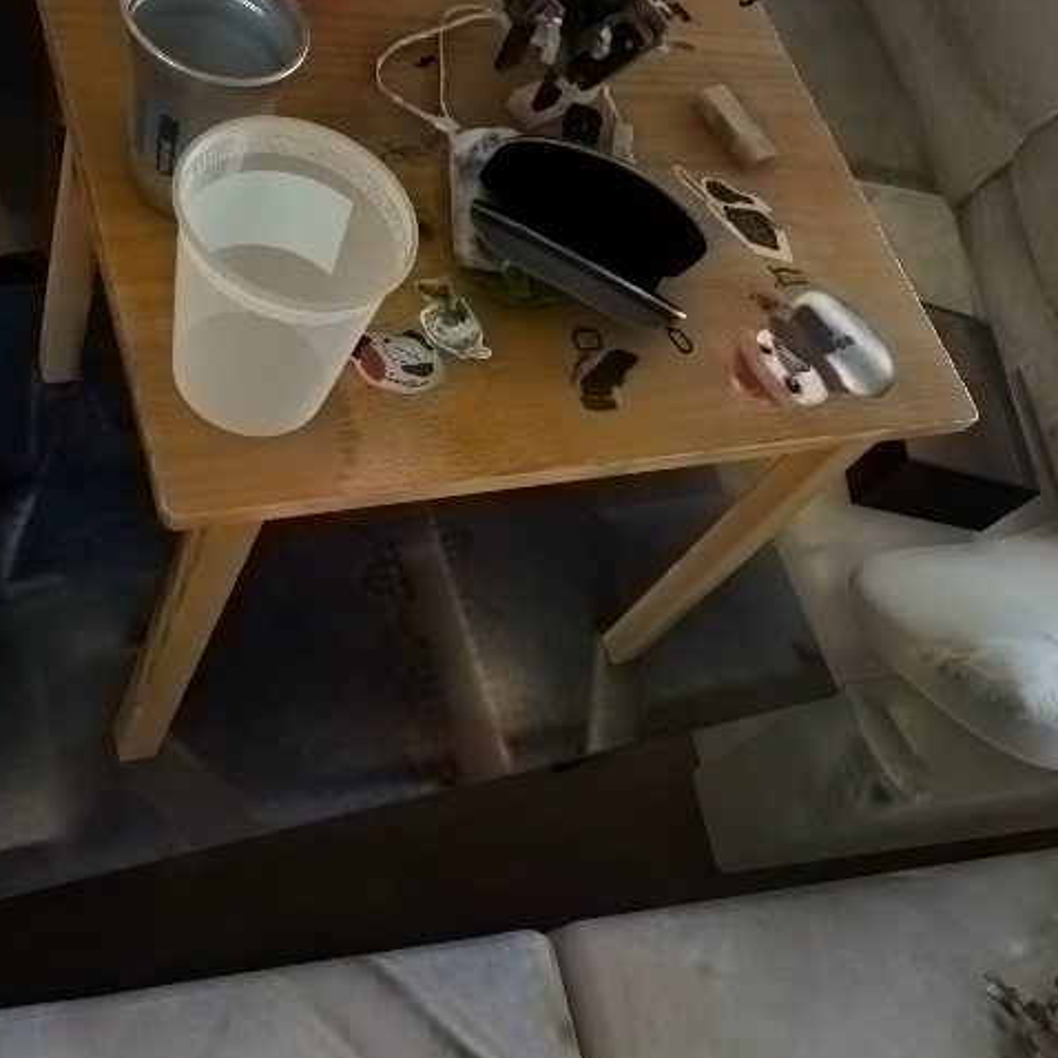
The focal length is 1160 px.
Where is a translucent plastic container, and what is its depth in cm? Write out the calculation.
Pixel: (302, 204)
Endpoints: (295, 120), (295, 429)
Apparent span = 429 - 120 = 309 px
Actual span ≈ 16.1 cm
Depth = focal length · actual span / apparent span = 1160 · 16.1 / 309 = 60.4 cm
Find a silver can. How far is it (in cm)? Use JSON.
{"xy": [235, 40], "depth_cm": 66.9}
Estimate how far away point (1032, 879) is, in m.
1.43
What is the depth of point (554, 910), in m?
1.57
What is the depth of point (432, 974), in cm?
113.3
